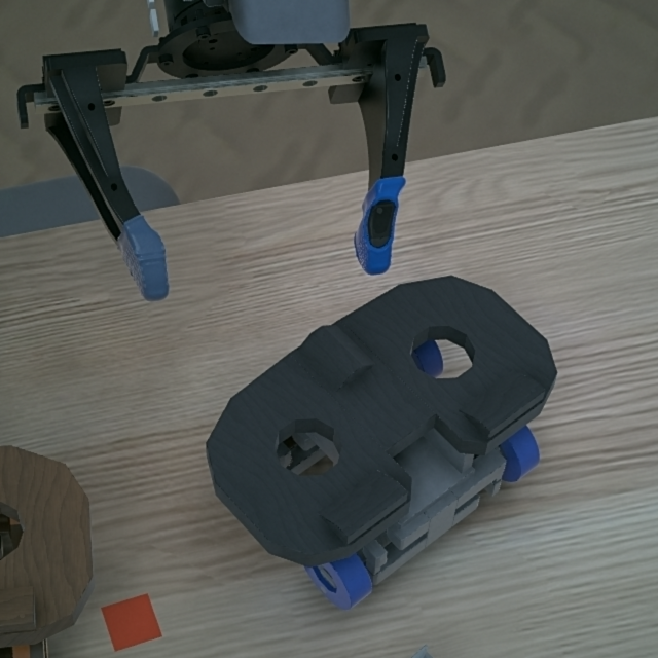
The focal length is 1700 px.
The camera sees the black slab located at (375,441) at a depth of 0.651 m.
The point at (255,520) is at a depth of 0.630 m.
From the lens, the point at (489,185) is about 0.812 m away.
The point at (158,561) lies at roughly 0.690 m from the camera.
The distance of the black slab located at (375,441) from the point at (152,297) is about 0.101 m.
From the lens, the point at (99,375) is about 0.741 m away.
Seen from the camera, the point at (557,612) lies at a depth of 0.685 m.
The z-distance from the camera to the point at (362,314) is 0.686 m.
